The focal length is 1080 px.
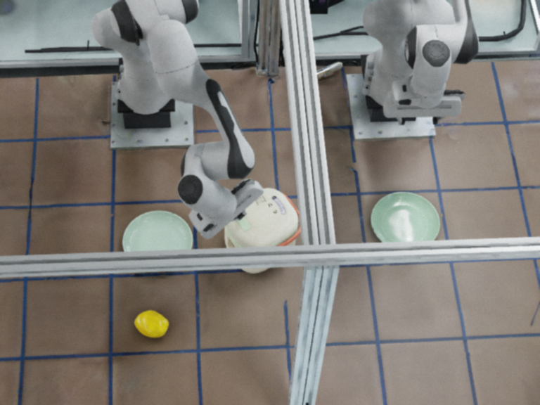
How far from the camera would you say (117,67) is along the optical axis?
14.668ft

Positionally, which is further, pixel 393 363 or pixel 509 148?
pixel 509 148

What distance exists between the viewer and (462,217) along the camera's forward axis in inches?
124.64

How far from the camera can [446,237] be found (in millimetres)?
3129

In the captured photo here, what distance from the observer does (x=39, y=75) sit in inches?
174.63

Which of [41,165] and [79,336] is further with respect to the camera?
[41,165]

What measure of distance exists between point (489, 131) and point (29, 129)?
4.622ft

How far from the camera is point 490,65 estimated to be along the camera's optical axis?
347.0cm

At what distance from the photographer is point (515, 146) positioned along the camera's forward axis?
3305 mm

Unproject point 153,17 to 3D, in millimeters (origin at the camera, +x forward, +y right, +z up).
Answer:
(2599, -280, 444)

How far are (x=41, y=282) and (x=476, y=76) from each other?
1.502 meters

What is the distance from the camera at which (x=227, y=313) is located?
2981 mm

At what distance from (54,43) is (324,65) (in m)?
1.111

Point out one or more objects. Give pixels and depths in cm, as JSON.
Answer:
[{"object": "yellow fruit", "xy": [145, 319], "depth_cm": 290.8}]

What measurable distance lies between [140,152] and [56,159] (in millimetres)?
252

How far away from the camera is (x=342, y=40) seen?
4.429 m

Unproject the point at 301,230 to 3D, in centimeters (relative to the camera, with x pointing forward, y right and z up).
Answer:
(208.4, 6.2, -5.4)
